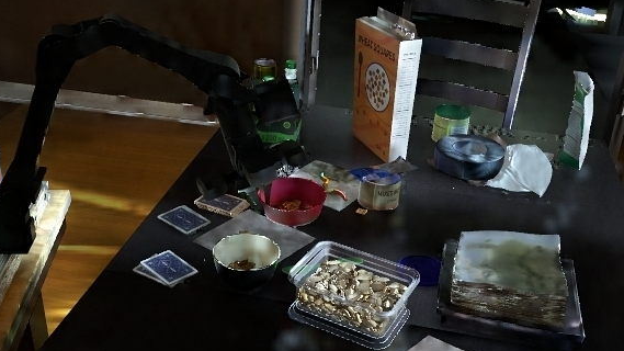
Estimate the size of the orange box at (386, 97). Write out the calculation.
True span ≈ 33.7 cm
Edges: (384, 161), (389, 12)
Span in the image = sqrt((389 - 384)^2 + (161 - 12)^2) = 149 px
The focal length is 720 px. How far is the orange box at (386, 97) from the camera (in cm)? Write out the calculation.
Distance from the camera = focal length * true span / span in the image = 720 * 33.7 / 149 = 162.8 cm
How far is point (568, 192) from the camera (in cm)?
157.0
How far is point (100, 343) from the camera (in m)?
1.083
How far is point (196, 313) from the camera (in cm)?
115.6
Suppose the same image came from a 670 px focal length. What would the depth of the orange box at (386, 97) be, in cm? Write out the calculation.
Distance from the camera = focal length * true span / span in the image = 670 * 33.7 / 149 = 151.5 cm
